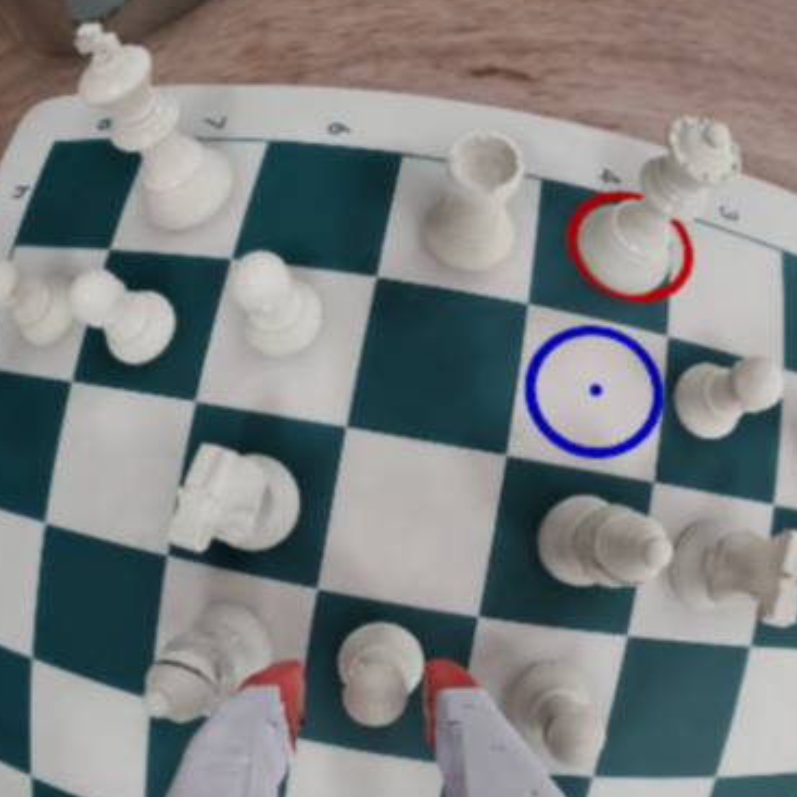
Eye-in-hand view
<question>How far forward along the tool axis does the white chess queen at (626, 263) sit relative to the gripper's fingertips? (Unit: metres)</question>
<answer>Approx. 0.058 m.</answer>
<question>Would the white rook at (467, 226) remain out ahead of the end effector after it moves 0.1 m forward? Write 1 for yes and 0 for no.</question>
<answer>0</answer>
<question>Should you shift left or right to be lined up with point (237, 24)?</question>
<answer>Left.</answer>
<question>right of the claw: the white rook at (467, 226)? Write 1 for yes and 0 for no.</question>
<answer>1</answer>
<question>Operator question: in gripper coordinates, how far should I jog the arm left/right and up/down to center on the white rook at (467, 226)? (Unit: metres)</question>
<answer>Right by 0.024 m, then up by 0.077 m.</answer>
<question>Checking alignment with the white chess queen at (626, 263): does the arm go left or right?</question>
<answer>Right.</answer>
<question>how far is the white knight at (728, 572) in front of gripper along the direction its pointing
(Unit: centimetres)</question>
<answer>Approx. 1.5 cm.</answer>
